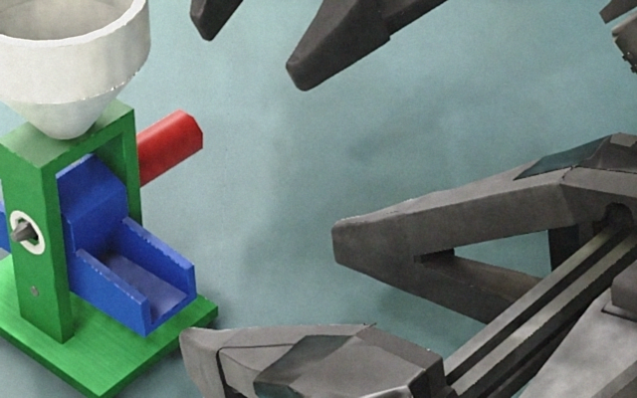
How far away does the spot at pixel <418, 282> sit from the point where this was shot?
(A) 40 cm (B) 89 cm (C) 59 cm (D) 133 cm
A
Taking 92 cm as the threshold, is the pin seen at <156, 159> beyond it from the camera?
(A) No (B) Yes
A
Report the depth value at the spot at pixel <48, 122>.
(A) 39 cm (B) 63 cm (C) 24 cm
A
